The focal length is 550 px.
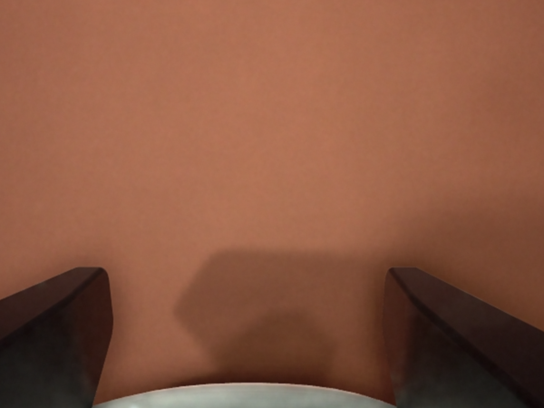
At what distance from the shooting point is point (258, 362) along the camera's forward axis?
0.087 metres

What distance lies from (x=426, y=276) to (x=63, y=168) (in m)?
0.062

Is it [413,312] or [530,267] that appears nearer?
[413,312]

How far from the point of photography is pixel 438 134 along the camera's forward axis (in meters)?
0.094

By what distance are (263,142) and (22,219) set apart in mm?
43

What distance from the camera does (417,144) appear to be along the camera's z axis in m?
0.094

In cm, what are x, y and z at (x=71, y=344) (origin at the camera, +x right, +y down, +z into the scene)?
(-2.3, 1.6, 6.4)

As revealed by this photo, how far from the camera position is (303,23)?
98mm

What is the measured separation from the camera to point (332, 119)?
9.5 centimetres

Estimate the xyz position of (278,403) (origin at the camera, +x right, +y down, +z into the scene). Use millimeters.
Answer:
(1, 25, 69)

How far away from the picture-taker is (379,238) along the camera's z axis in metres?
0.091

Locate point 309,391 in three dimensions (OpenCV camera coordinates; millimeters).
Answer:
(5, 24, 70)

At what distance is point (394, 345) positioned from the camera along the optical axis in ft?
0.234

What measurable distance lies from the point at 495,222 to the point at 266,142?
41 mm

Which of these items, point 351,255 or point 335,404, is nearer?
point 335,404

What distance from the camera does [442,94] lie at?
96 mm

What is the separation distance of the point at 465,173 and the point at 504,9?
0.032 metres

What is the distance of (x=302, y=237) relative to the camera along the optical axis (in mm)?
91

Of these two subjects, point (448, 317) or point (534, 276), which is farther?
point (534, 276)

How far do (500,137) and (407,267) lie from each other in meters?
0.035
